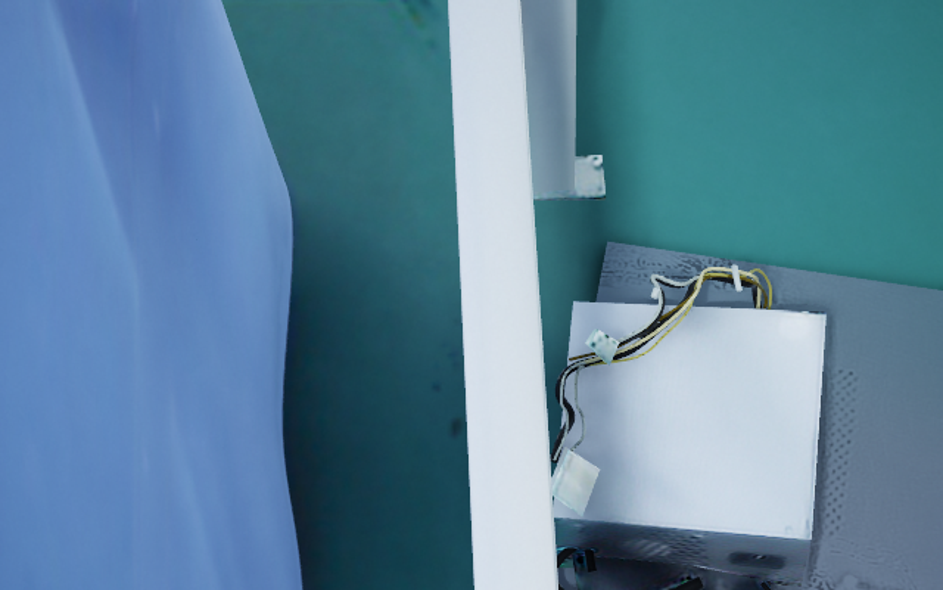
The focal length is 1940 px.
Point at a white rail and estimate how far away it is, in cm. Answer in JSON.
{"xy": [488, 185], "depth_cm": 78.8}
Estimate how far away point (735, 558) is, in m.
1.140
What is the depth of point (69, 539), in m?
0.678
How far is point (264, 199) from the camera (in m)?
1.215
